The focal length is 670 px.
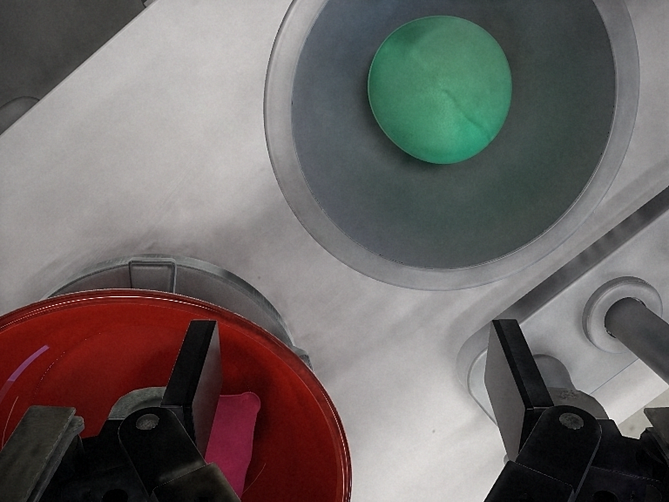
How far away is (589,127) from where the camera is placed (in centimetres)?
31.3

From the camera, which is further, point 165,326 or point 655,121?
point 655,121

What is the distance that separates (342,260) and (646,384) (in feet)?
0.585

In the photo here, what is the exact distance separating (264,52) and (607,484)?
201 mm

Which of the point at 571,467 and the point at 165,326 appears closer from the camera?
the point at 571,467

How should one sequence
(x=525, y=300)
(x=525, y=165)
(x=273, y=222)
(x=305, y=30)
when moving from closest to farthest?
1. (x=305, y=30)
2. (x=273, y=222)
3. (x=525, y=300)
4. (x=525, y=165)

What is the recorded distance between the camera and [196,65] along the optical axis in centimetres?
26.6

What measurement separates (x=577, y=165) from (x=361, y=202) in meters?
0.104

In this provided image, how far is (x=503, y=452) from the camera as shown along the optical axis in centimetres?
35.0

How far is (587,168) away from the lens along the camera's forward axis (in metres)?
0.309

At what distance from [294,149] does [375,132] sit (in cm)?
7.9

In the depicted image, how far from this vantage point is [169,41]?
0.859ft

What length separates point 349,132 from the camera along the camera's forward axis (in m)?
0.339

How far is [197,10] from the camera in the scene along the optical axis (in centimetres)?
26.0

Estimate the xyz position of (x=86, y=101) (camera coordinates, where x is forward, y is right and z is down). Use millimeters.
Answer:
(265, -98, -59)

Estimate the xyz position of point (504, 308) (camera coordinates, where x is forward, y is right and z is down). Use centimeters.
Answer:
(32.2, 8.2, 2.8)

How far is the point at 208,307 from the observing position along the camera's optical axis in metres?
0.218
